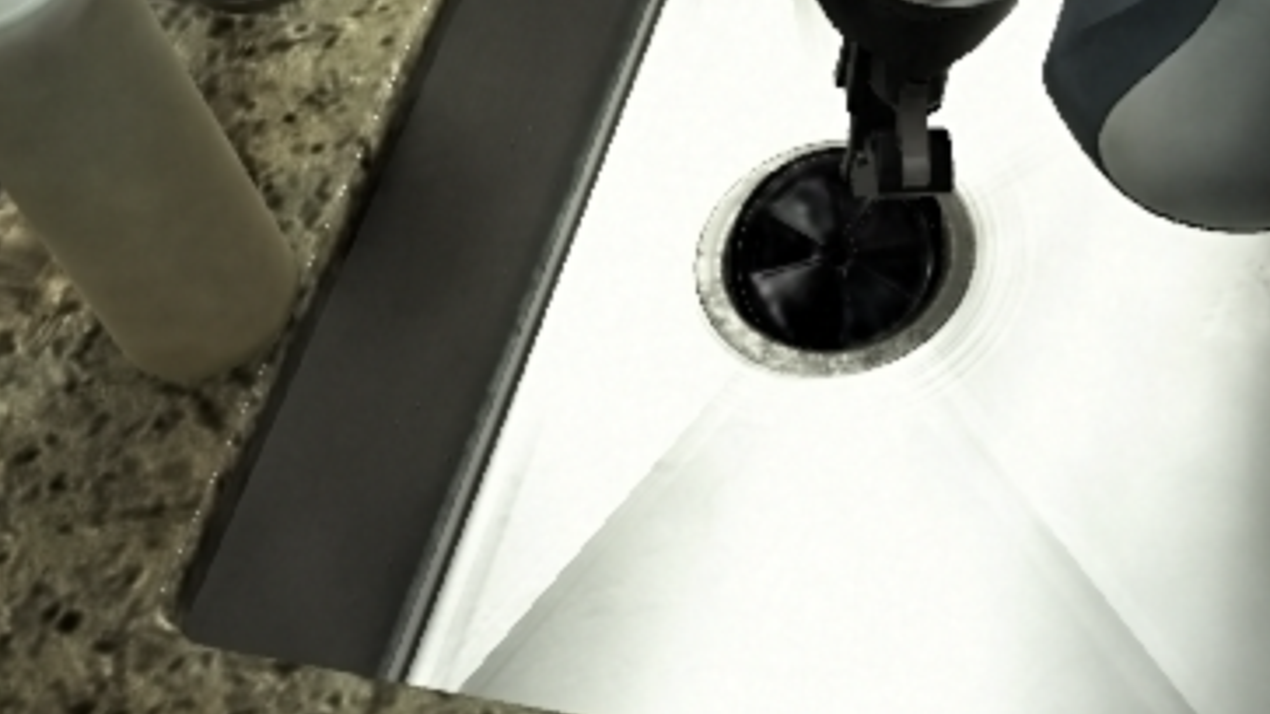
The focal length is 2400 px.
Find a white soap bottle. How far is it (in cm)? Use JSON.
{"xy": [96, 176], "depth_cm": 67.3}
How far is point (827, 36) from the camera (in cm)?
102.4
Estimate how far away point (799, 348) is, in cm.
93.5
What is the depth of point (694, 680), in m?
0.849
